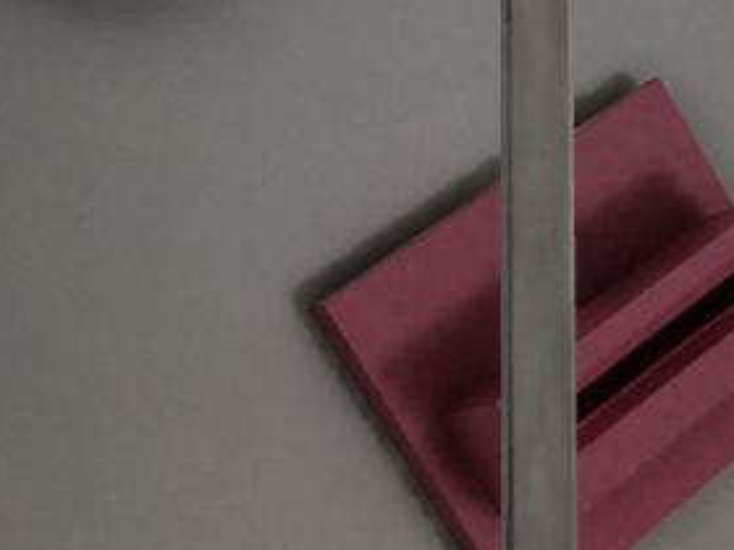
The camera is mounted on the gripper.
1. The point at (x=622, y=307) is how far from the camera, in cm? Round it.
approx. 39 cm
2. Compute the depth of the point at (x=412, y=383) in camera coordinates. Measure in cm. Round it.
approx. 39 cm
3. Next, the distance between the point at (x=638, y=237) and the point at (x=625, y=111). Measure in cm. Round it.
approx. 3 cm
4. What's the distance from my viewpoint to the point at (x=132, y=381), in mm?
approx. 375 mm
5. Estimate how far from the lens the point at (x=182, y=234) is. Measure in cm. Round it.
approx. 38 cm
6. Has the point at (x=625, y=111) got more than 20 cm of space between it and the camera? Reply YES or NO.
YES
